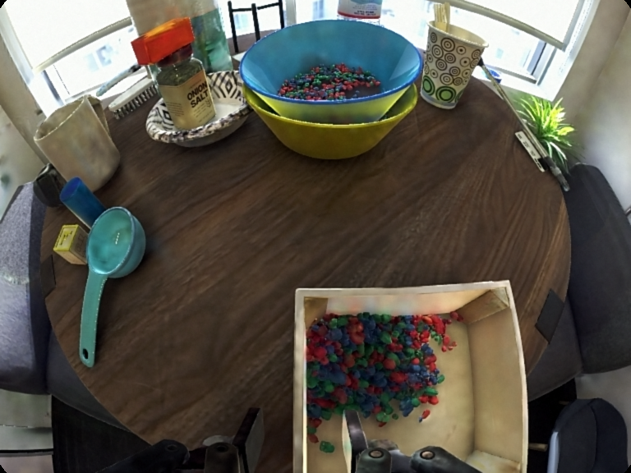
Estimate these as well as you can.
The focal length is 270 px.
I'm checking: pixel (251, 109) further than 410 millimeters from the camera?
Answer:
No.
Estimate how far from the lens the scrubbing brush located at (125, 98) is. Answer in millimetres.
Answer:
317 millimeters.
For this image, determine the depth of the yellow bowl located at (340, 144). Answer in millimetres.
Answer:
220 millimeters.
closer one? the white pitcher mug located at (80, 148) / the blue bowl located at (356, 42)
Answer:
The white pitcher mug.
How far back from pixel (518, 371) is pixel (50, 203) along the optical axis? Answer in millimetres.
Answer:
113 millimeters.
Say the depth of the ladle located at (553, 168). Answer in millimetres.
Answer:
268 millimeters.
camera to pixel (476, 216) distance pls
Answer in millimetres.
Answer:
233 millimeters.
